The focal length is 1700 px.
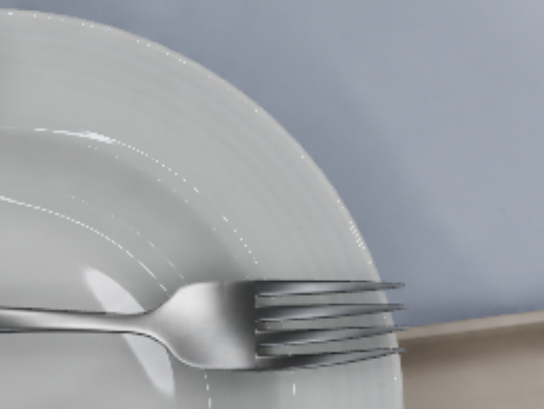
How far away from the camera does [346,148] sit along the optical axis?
0.523 m

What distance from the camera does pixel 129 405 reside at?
452mm

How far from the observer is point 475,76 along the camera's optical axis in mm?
533

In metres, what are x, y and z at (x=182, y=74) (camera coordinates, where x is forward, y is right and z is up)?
(0.453, -0.024, 0.034)

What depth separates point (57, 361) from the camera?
45.3 centimetres

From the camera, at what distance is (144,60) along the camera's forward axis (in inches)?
17.84

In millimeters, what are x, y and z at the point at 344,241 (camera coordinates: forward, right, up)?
(444, 19, -10)

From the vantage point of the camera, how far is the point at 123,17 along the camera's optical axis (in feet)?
1.741

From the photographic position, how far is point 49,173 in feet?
1.512

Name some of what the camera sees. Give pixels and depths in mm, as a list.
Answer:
- silver fork (226, 340): 440 mm

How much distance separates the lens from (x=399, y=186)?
1.708 ft
